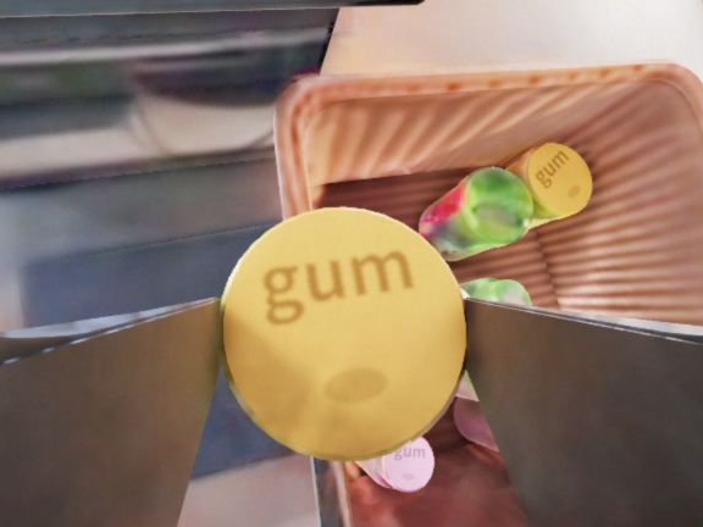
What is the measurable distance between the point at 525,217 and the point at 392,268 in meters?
0.267

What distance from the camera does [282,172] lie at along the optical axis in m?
0.202

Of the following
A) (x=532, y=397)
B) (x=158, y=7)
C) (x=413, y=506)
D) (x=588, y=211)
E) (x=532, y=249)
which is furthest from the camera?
(x=532, y=249)

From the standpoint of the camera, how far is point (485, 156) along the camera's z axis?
1.337 feet

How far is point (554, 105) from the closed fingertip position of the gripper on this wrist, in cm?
27.4

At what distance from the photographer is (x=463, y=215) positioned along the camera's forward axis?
12.82 inches

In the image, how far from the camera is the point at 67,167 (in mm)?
312

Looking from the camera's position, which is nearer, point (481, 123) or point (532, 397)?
point (532, 397)

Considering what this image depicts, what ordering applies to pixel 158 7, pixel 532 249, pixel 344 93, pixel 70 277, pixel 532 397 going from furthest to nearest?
pixel 532 249 → pixel 70 277 → pixel 344 93 → pixel 158 7 → pixel 532 397

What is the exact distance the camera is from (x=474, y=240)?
33.6cm

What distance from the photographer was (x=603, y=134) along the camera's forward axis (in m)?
0.355

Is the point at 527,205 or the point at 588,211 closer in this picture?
the point at 527,205

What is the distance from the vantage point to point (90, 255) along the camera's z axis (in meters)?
0.325

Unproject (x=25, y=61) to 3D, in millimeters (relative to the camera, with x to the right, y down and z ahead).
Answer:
(-241, -149, 272)

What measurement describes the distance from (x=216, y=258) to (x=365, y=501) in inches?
9.29

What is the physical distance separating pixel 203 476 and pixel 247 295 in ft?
0.954

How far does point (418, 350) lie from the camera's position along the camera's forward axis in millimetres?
102

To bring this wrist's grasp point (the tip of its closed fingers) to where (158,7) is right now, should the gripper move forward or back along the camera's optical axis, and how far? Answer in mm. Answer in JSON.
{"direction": "forward", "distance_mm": 53}

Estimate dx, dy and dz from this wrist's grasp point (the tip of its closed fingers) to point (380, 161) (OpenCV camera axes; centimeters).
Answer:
(2.8, -10.3, 24.1)

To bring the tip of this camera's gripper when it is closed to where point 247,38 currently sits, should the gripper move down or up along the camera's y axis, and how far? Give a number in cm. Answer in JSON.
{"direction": "up", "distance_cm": 19.5}

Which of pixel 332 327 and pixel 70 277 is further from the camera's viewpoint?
pixel 70 277

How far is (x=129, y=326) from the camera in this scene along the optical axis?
2.15 inches

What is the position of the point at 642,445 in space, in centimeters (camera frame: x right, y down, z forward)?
(3.7, 2.4, 5.5)

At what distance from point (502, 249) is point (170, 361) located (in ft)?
1.335

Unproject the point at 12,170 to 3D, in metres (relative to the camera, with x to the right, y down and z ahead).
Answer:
(-0.276, -0.076, 0.299)

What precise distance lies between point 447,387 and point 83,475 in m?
0.079

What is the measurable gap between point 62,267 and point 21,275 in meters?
0.032
